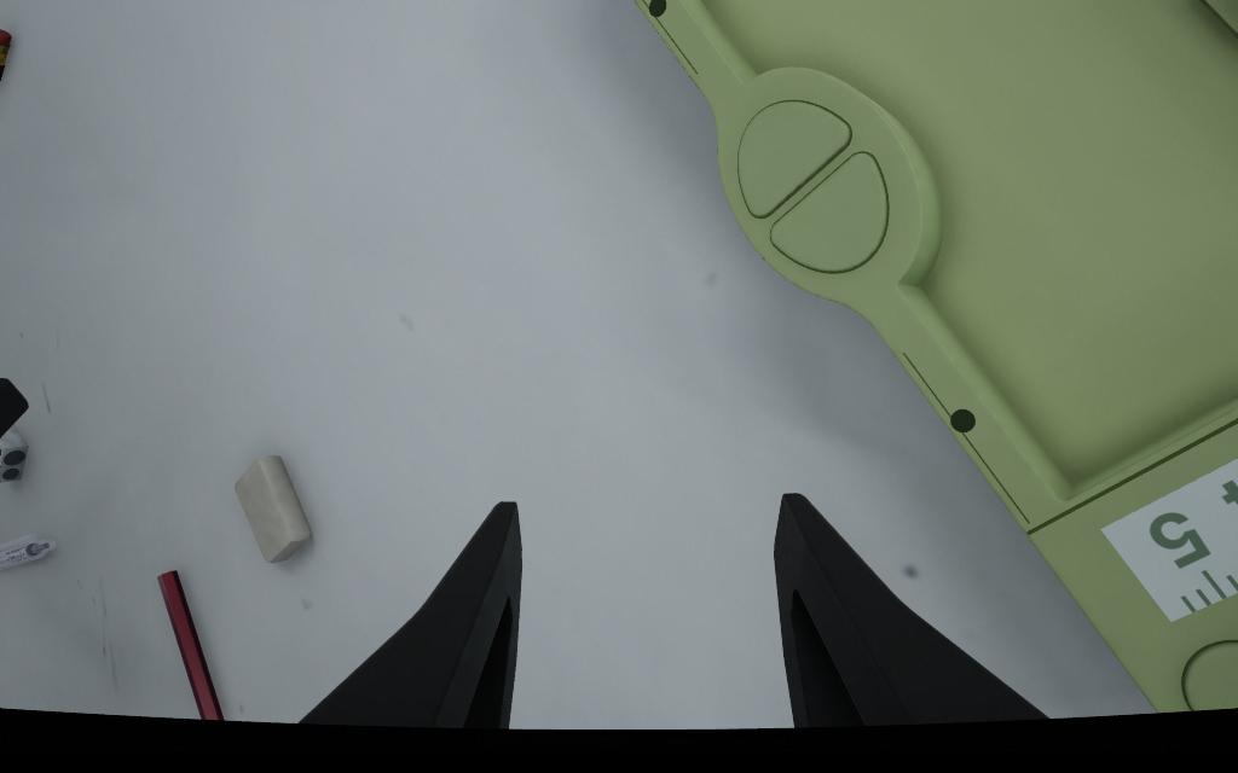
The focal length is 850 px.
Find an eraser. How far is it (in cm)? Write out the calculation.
Position in the image: (267, 510)
Edges: (253, 462), (292, 555)
Size in pixels = sqrt((292 - 253)**2 + (555 - 462)**2) = 101 px
Physical size ~ 4.0 cm
Distance from the camera = focal length * physical size / size in pixels = 850 * 4.0 / 101 = 33.7 cm
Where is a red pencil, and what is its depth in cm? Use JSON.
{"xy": [190, 639], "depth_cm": 38.5}
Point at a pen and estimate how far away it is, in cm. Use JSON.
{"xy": [24, 554], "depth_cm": 45.9}
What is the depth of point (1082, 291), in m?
0.160
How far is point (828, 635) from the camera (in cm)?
10.6
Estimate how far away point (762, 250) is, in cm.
17.7
